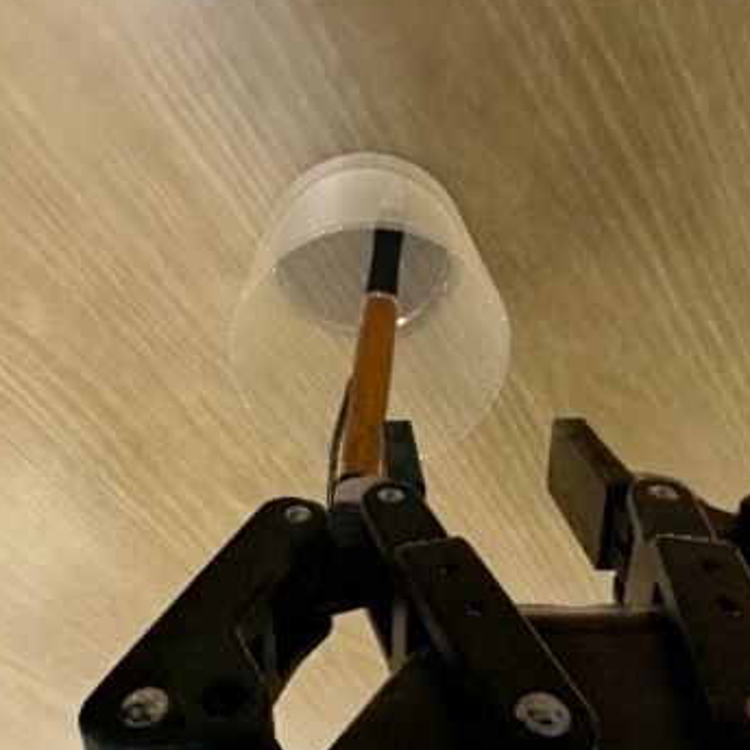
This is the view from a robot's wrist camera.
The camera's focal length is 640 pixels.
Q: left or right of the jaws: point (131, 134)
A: Left
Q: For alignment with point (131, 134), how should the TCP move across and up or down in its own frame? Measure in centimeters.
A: 11.7 cm to the left and 8.0 cm up
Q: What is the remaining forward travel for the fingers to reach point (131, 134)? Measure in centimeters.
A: About 10.1 cm
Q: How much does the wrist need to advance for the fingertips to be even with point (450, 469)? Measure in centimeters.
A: About 13.0 cm
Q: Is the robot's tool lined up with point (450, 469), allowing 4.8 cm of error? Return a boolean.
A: False
